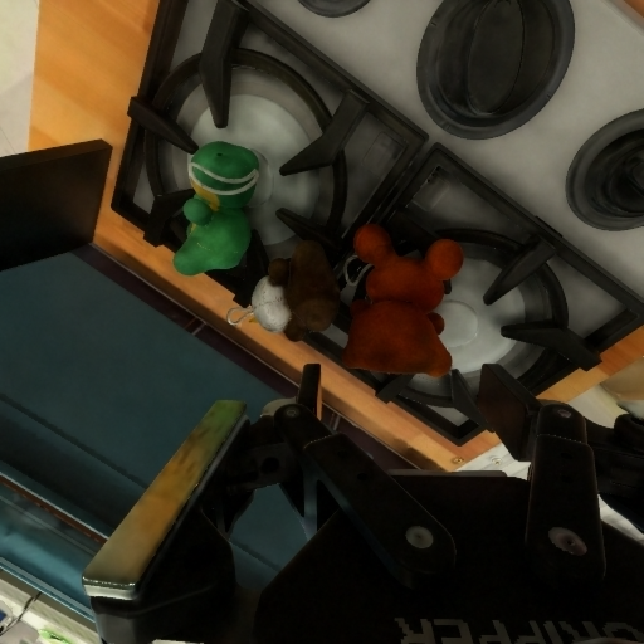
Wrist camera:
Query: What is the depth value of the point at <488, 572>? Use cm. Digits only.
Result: 6.6
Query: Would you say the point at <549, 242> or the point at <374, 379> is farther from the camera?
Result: point at <374, 379>
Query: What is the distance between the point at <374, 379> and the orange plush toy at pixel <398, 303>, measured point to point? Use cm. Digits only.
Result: 8.8
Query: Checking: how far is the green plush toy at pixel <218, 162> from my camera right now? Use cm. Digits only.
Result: 17.0
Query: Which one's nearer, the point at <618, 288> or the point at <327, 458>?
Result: point at <327, 458>
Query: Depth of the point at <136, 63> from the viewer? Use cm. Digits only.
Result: 21.1
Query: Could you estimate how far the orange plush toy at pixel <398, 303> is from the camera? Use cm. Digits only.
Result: 17.4
